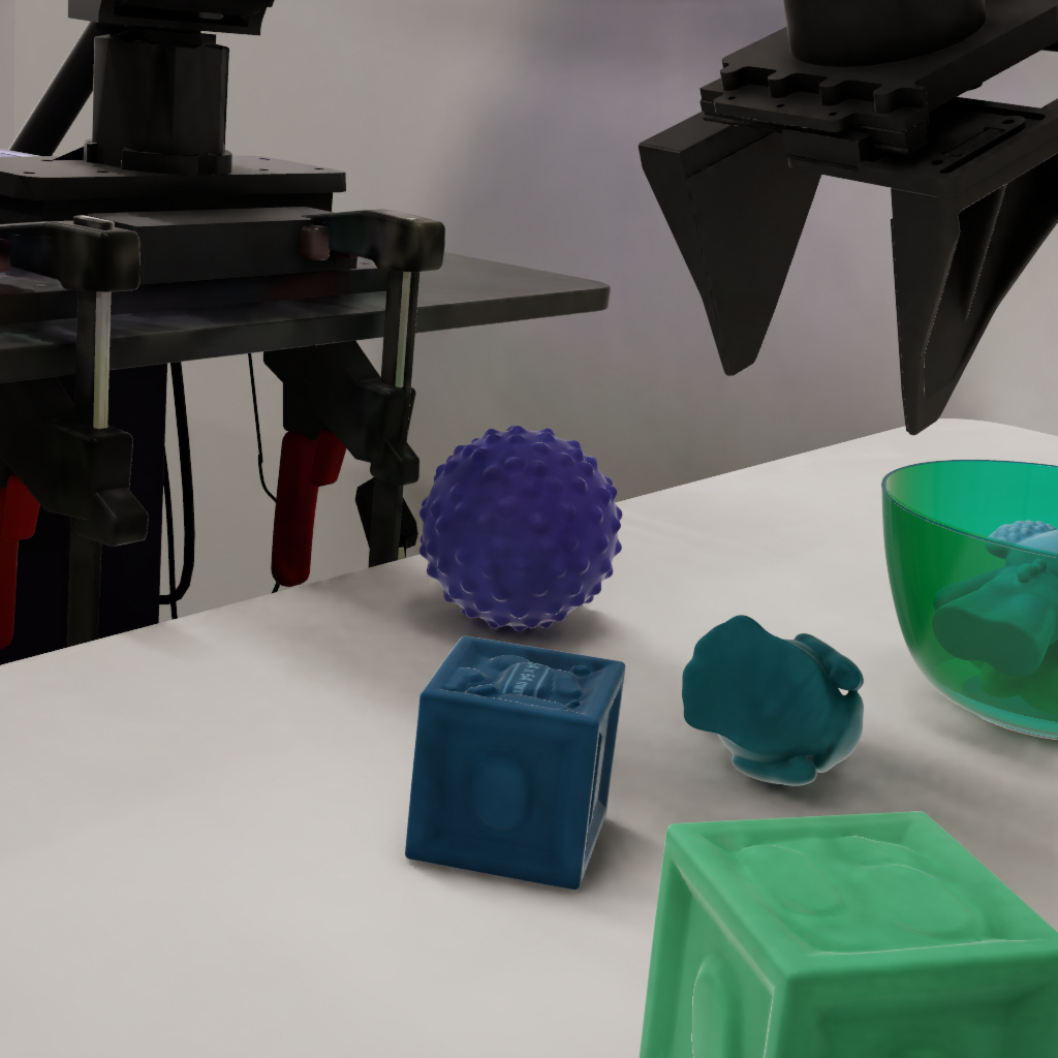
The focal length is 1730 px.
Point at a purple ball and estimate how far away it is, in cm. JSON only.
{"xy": [503, 527], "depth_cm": 68.3}
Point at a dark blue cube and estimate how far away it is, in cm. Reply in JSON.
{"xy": [537, 774], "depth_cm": 50.7}
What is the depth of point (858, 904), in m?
0.296
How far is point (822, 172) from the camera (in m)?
0.487
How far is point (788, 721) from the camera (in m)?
0.576
